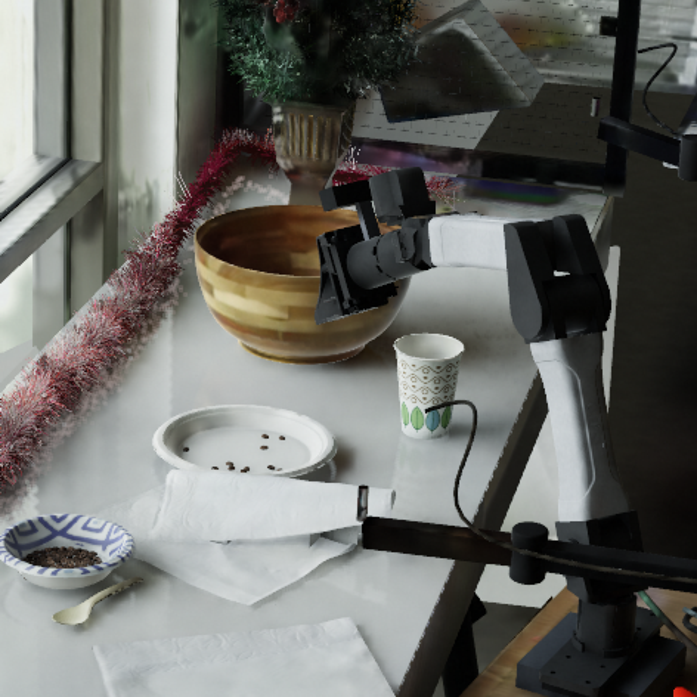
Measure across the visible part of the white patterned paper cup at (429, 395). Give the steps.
Real span ≈ 13.6 cm
Endpoints: (429, 333), (429, 439)
Apparent span = 439 - 333 = 106 px
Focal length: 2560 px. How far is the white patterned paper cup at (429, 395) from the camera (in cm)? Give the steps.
Distance from the camera = focal length · real span / apparent span = 2560 · 13.6 / 106 = 328.5 cm
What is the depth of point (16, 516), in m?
2.934
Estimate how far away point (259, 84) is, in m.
3.730
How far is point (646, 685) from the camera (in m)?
2.697
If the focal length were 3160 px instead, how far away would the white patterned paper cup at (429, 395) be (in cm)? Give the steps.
Distance from the camera = focal length · real span / apparent span = 3160 · 13.6 / 106 = 405.4 cm
